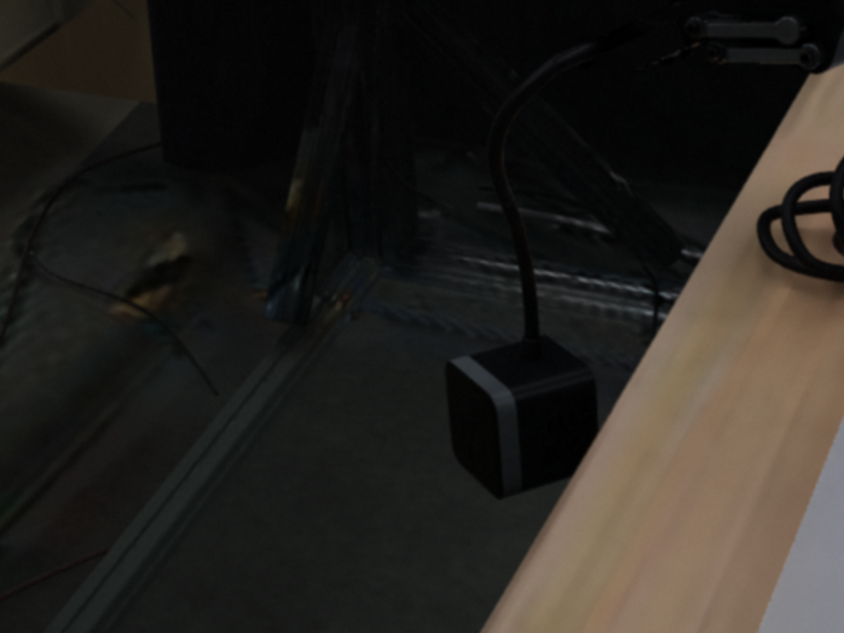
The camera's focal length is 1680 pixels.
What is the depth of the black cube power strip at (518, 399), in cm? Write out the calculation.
Actual size ≈ 7.5 cm
Edge pixels: (502, 346), (546, 485)
Apparent size = √((546 − 502)² + (485 − 346)²) = 146 px
Depth = focal length × actual size / apparent size = 1680 × 7.5 / 146 = 86.3 cm
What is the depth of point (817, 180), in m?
0.864
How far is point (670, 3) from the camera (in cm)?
69.9
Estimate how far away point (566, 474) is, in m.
0.845
